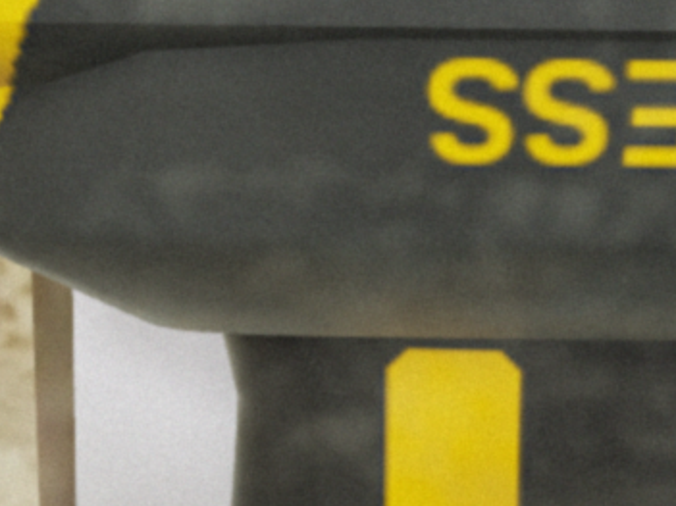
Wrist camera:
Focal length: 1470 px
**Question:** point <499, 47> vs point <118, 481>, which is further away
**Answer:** point <118, 481>

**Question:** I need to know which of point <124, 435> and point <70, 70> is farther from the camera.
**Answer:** point <124, 435>

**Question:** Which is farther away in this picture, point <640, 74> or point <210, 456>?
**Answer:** point <210, 456>

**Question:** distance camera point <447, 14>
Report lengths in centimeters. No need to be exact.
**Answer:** 6

